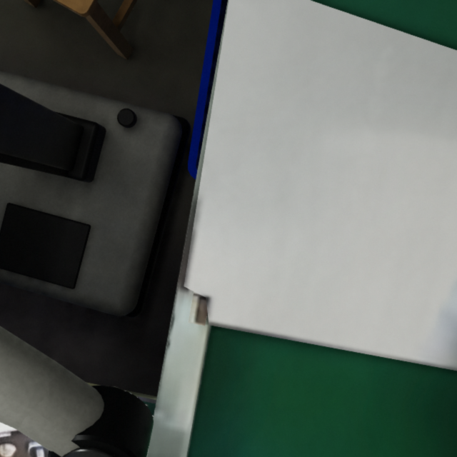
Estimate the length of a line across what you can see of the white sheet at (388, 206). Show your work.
True span ≈ 44.7 cm
Edges: (361, 353), (420, 37)
Span in pixels = √((420 - 361)² + (353 - 37)²) = 321 px
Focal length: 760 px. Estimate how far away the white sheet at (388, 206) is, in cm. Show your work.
Depth = focal length × true span / span in pixels = 760 × 44.7 / 321 = 105.8 cm
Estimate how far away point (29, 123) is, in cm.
127.8
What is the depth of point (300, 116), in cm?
107.1
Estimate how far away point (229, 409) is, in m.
1.103
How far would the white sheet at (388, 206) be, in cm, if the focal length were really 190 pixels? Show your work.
Depth = focal length × true span / span in pixels = 190 × 44.7 / 321 = 26.5 cm
